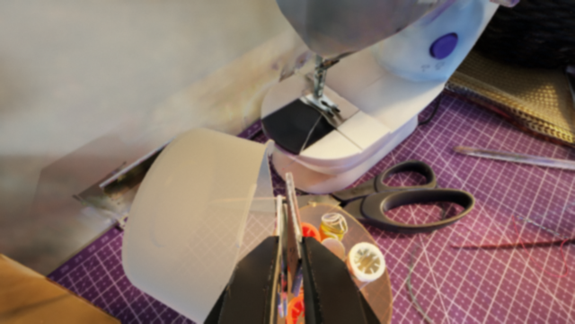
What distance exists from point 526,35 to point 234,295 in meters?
0.416

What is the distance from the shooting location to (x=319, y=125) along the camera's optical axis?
0.184 meters

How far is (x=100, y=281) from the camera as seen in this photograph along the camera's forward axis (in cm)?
18.4

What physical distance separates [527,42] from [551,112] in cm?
9.2

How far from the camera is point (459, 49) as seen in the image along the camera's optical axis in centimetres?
20.3

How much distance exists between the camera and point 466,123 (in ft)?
0.893

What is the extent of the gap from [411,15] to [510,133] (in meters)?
0.244

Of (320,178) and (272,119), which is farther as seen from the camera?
(320,178)

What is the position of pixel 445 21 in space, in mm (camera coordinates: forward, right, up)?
(182, 110, 98)

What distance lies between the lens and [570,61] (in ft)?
1.036

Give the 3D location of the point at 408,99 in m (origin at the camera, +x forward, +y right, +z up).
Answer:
(0.213, 0.098, 0.051)

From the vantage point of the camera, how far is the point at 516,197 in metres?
0.223

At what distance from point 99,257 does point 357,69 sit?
0.255 m

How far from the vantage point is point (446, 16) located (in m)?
0.178

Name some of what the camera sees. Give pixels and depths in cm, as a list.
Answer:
- thin flat strips (296, 278): 9.0 cm
- black handled scissors (364, 201): 20.6 cm
- clear pen (554, 162): 23.4 cm

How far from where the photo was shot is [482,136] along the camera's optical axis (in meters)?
0.262

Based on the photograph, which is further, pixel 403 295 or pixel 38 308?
pixel 403 295

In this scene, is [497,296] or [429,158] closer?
[497,296]
